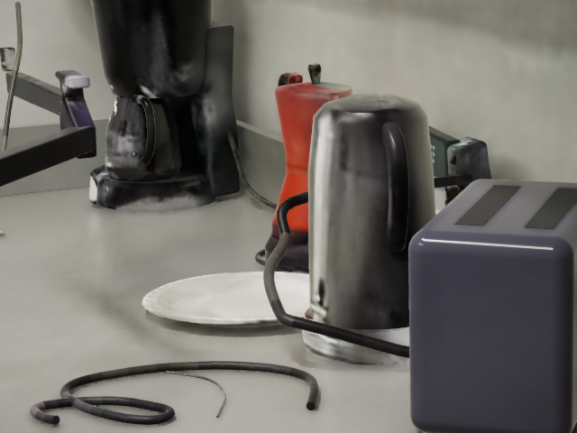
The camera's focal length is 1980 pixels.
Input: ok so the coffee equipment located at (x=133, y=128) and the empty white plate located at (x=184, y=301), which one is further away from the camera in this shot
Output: coffee equipment
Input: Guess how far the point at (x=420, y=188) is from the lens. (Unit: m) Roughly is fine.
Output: 2.1
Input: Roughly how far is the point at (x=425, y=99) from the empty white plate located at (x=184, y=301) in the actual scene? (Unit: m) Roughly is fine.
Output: 0.4
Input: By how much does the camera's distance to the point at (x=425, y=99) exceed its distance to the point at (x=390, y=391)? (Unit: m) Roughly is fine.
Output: 0.4
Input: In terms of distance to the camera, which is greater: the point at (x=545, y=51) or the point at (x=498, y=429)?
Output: point at (x=545, y=51)
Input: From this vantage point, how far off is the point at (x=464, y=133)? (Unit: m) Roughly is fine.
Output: 2.3
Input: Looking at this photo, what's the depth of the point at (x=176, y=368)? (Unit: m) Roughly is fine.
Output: 2.1
